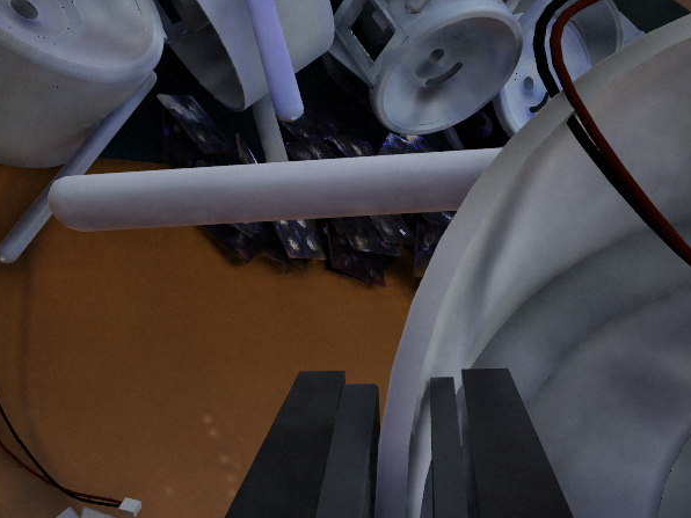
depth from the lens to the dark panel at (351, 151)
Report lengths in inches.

Roughly 18.4 inches.

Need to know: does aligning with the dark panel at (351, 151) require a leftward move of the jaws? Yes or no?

Yes

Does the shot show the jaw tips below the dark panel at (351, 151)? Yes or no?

Yes.

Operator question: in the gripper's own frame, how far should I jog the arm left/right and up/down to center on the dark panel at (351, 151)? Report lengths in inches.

Left 1.4 inches, down 1.0 inches.

